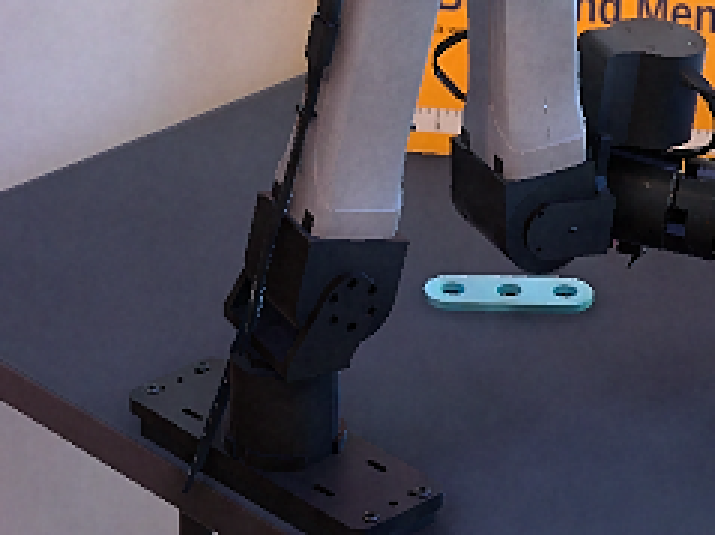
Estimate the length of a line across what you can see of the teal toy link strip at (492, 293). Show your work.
Physical size ≈ 10.2 cm
Edges: (425, 291), (592, 296)
Size in the image = √((592 − 425)² + (296 − 291)²) = 167 px
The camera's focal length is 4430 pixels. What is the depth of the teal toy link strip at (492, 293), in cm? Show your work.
Depth = focal length × physical size / size in the image = 4430 × 10.2 / 167 = 270.6 cm
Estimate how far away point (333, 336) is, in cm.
243.9
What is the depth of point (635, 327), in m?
2.688
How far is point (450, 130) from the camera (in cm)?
287.6
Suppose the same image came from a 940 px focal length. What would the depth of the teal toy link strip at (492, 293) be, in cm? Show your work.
Depth = focal length × physical size / size in the image = 940 × 10.2 / 167 = 57.4 cm
